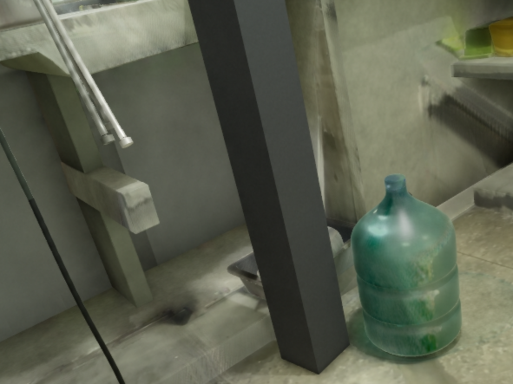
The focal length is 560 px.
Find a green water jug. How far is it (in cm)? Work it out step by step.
Location: (426, 283)
Edges: (396, 189), (418, 356)
Span in the image = sqrt((418 - 396)^2 + (356 - 189)^2) = 168 px
Physical span: about 44.1 cm
Distance from the camera = focal length * physical span / span in the image = 560 * 44.1 / 168 = 147.0 cm
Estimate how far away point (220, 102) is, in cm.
123.8
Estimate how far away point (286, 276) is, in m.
1.378
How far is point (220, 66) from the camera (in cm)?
118.4
